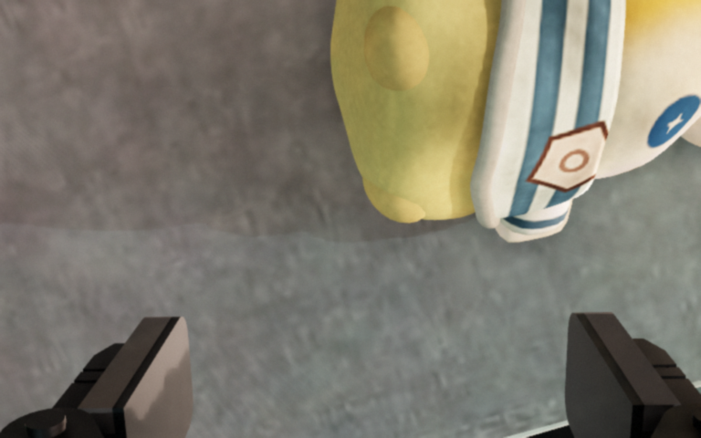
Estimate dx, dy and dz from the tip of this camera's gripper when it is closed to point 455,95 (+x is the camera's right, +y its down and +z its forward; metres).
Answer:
(0.030, -0.067, 0.119)

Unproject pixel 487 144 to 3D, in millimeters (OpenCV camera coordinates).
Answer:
(47, -25, 278)

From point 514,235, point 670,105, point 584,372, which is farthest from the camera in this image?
point 514,235

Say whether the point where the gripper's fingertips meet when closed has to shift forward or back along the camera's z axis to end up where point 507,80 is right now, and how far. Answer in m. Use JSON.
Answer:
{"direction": "forward", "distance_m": 0.115}

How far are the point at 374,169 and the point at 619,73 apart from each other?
9.2 centimetres

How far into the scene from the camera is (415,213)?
306mm

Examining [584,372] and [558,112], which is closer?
[584,372]

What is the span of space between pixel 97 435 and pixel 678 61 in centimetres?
25.3

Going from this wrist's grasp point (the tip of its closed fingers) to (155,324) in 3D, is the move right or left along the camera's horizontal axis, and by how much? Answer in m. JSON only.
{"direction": "left", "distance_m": 0.039}

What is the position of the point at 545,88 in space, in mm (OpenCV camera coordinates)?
(66, -44, 276)

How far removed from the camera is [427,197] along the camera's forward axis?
30.0 cm

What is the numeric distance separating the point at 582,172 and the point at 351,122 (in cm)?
8.7

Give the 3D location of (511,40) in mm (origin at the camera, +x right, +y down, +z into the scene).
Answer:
(52, -58, 266)

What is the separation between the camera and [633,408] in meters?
0.112

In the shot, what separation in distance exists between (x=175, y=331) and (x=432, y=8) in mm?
163

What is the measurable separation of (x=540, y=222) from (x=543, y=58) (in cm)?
9.1

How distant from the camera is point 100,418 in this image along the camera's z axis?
11.5 centimetres

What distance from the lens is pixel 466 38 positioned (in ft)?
0.881

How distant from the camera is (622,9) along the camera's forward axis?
0.922 feet

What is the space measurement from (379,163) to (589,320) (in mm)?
162

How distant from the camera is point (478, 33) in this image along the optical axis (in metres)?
0.269

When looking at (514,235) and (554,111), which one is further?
(514,235)

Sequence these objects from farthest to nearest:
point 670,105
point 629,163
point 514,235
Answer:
point 514,235, point 629,163, point 670,105

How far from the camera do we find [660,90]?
11.45 inches

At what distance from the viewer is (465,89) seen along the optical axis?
0.890 feet

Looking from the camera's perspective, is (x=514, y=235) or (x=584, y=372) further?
(x=514, y=235)

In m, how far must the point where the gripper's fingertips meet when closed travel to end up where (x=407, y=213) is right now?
0.156
